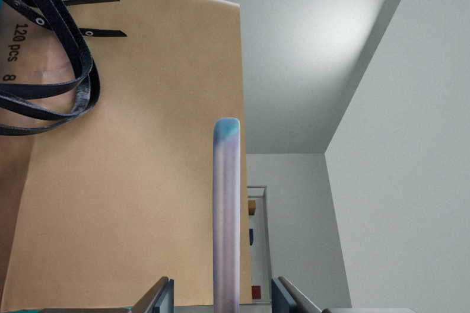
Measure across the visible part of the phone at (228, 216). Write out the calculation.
Actual size ≈ 1.2 cm
Opposite edges: (212, 216), (239, 216)
Size in the image = 239 − 212 = 27 px
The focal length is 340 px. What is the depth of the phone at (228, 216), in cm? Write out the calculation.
Depth = focal length × actual size ÷ size in the image = 340 × 1.2 ÷ 27 = 15.1 cm
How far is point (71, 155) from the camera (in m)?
0.427
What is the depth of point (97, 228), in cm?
40.3
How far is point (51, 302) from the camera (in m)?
0.359
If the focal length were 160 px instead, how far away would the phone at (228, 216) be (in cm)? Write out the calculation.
Depth = focal length × actual size ÷ size in the image = 160 × 1.2 ÷ 27 = 7.1 cm
